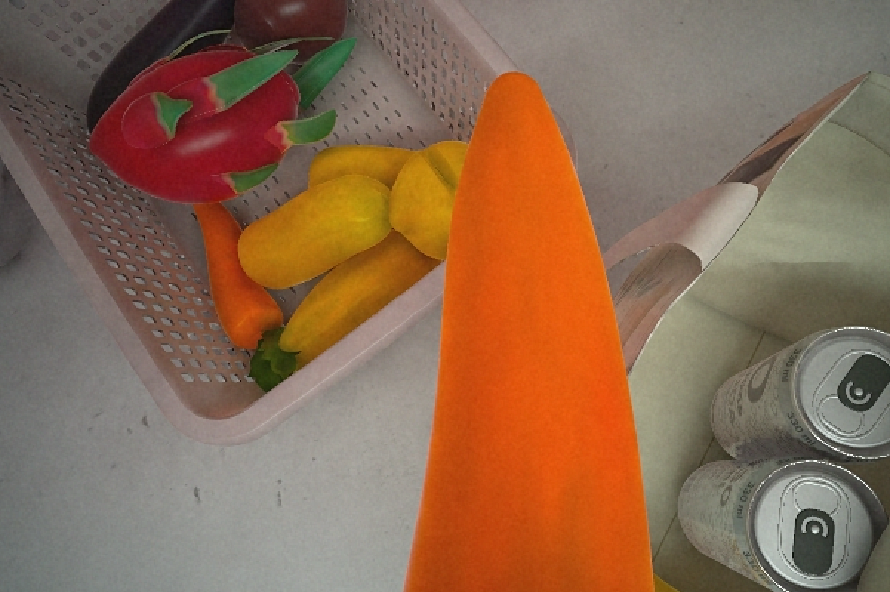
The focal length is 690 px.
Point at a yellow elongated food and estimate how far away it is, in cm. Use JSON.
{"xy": [351, 209], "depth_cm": 39.1}
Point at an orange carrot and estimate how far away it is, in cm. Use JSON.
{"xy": [538, 496], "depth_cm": 9.3}
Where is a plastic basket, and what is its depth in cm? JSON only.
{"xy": [242, 421], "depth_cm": 35.0}
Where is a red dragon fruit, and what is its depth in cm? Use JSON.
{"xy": [234, 108], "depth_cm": 41.1}
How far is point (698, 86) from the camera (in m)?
0.477
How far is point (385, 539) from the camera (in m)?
0.433
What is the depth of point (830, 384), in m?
0.278
